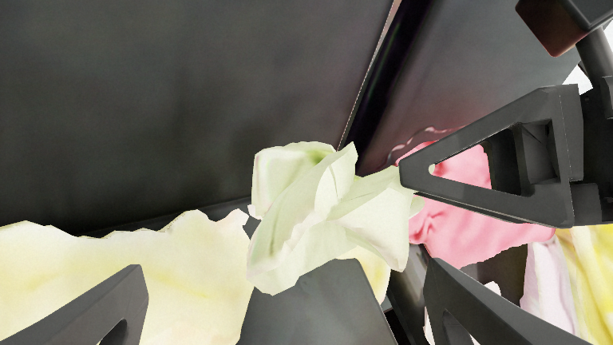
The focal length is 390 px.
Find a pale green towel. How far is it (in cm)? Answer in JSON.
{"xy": [300, 211], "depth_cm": 19.7}
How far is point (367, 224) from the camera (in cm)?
19.4
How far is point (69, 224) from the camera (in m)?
0.34
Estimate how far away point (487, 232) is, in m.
0.52
